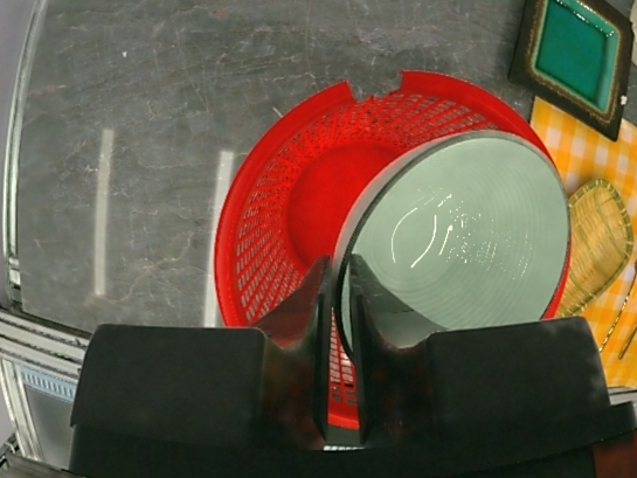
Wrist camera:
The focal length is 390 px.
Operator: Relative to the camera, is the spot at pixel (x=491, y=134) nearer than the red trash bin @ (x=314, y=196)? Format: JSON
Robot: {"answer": true}
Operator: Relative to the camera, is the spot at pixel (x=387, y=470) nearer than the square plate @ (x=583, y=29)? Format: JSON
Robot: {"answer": true}
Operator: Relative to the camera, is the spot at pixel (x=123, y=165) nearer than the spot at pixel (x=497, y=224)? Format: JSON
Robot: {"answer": false}
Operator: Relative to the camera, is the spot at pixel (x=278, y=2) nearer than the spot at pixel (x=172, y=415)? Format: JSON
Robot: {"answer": false}
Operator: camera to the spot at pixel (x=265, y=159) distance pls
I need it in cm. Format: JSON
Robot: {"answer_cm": 21.8}
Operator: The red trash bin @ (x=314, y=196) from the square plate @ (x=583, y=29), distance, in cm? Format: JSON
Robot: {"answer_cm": 46.0}
